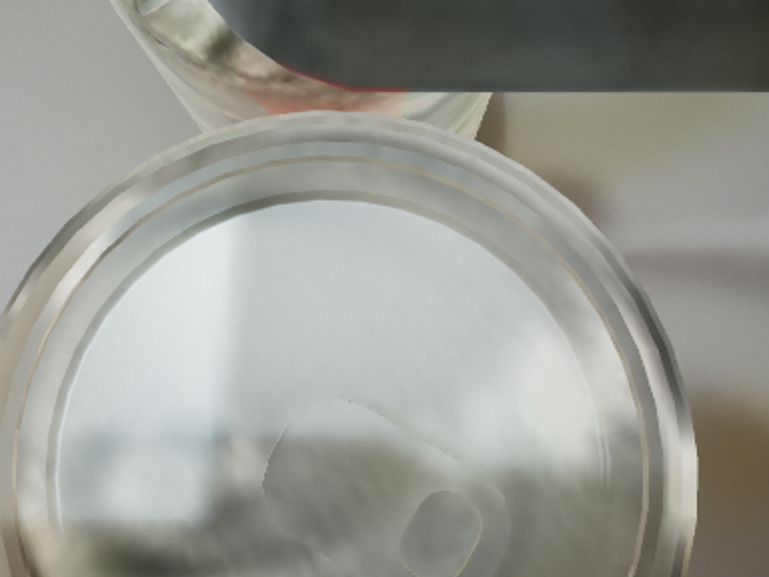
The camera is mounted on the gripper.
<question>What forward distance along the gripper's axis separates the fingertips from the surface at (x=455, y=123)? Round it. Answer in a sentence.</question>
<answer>Depth-wise, along the approach, the surface at (x=455, y=123) lies in front of the fingers by 5 cm.</answer>
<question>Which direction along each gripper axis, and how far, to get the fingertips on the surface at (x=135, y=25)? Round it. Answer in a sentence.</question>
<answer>In the gripper frame, the offset from the fingertips to the surface at (x=135, y=25) is 3 cm left, 5 cm up and 2 cm forward.</answer>
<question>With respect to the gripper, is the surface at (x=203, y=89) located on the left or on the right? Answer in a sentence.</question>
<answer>The surface at (x=203, y=89) is positioned to the gripper's left.</answer>
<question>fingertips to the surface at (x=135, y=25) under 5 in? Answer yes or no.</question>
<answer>yes</answer>
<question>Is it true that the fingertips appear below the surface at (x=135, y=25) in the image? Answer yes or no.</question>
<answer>Yes.</answer>
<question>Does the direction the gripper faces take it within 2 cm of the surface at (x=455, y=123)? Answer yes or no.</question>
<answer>no</answer>
